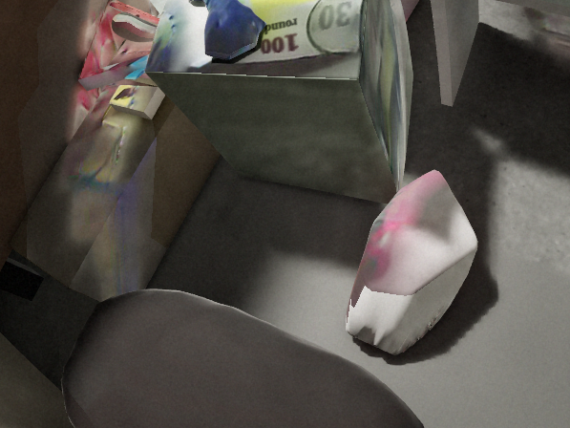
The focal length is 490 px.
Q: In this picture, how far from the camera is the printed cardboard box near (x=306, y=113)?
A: Around 0.49 m.
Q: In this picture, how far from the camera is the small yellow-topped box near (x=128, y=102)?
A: Around 0.64 m.
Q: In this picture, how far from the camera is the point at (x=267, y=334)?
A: Around 0.46 m.
